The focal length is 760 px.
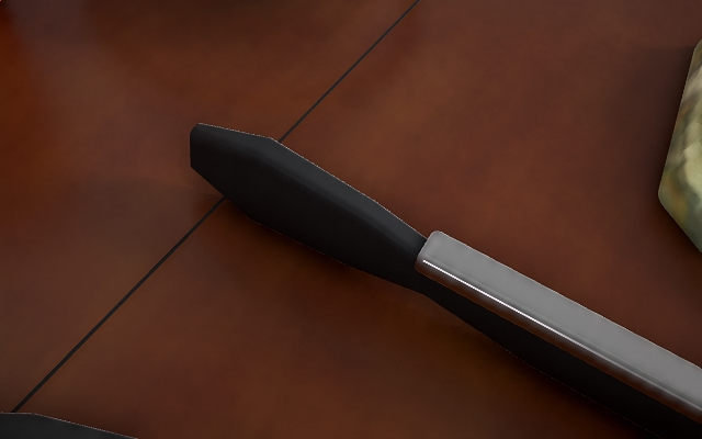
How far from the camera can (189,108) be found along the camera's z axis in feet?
0.775

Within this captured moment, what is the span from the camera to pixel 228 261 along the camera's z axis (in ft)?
0.671

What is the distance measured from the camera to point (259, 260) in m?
0.206

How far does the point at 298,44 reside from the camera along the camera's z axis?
0.261 meters

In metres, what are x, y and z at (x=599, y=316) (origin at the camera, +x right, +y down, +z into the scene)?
(0.059, 0.023, 0.181)

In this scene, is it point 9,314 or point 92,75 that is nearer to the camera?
point 9,314

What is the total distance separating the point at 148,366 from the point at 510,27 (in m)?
0.181

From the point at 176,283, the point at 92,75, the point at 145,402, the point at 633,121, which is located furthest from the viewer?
the point at 633,121

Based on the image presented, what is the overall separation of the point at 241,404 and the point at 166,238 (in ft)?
0.171

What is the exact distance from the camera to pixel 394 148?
23.8 centimetres

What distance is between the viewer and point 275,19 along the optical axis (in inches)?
10.52

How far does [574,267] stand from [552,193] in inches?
1.07

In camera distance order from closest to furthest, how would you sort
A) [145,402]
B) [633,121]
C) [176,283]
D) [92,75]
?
[145,402] → [176,283] → [92,75] → [633,121]

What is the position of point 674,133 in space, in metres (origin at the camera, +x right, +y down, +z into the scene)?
(0.109, -0.029, 0.257)

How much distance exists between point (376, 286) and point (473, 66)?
0.100 metres

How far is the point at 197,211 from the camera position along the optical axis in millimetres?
213

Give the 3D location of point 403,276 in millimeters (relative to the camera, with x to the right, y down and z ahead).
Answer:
(13, 14, 195)

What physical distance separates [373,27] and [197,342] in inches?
5.39

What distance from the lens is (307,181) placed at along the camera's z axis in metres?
0.189

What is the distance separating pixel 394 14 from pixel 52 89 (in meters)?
0.121

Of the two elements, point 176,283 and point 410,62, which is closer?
point 176,283

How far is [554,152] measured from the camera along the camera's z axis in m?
0.247
